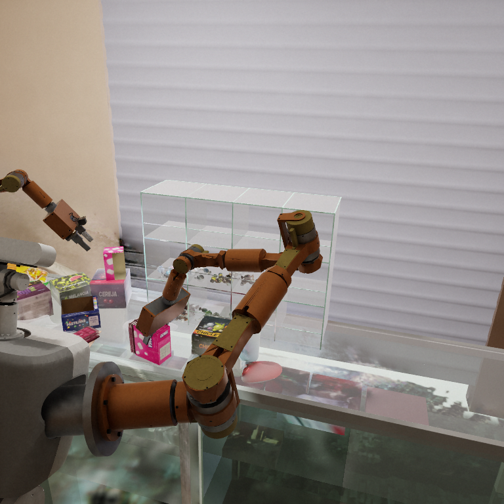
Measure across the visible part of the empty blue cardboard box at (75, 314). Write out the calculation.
True span ≈ 11.5 cm
Opposite edges: (61, 316), (98, 311)
Span in the image = √((98 - 61)² + (316 - 311)²) = 37 px
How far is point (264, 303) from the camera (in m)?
0.852
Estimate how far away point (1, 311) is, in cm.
83.3
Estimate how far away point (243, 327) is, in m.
0.818
